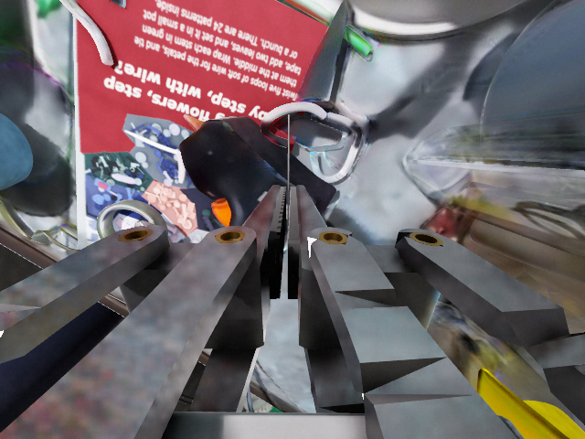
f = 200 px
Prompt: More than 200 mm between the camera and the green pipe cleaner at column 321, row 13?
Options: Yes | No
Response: No

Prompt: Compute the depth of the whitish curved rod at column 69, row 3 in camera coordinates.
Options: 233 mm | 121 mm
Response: 121 mm

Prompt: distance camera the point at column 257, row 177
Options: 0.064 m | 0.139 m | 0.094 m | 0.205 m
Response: 0.139 m

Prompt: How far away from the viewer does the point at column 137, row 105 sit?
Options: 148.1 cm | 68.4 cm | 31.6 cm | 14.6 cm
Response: 14.6 cm

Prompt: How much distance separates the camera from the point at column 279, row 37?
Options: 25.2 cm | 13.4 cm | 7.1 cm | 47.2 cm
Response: 13.4 cm

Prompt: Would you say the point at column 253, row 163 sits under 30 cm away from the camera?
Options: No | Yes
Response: Yes

